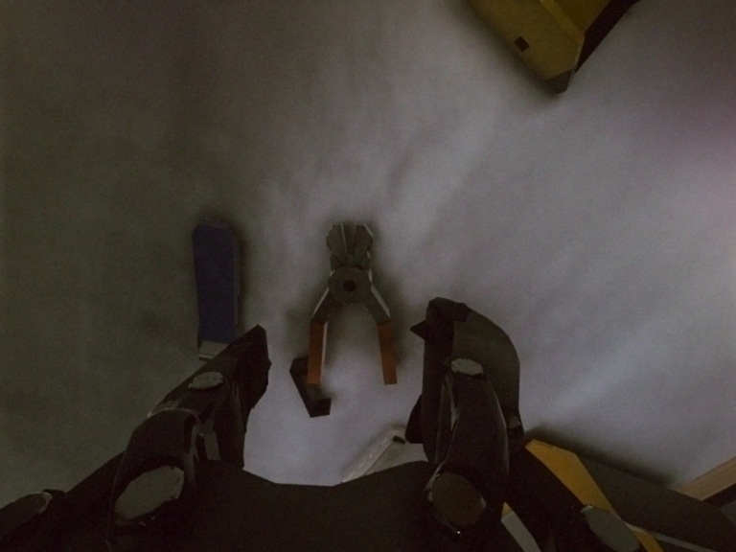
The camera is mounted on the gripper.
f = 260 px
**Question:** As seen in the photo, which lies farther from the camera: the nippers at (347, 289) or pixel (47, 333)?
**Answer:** Pixel (47, 333).

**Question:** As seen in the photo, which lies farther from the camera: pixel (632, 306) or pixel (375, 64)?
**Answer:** Pixel (632, 306).

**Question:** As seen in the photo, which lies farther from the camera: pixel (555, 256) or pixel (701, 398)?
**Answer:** Pixel (701, 398).

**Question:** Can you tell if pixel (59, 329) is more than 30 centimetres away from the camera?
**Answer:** No.

